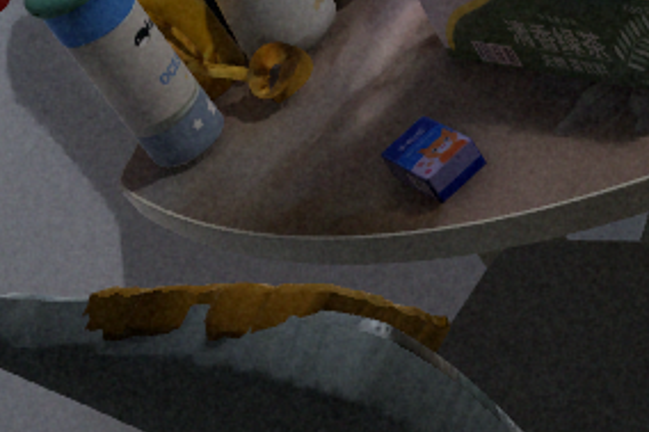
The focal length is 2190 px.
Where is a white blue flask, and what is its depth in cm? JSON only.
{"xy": [131, 88], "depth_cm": 181.0}
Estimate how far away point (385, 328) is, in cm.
138.3
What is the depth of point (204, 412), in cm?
154.1
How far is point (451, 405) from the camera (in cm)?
144.1
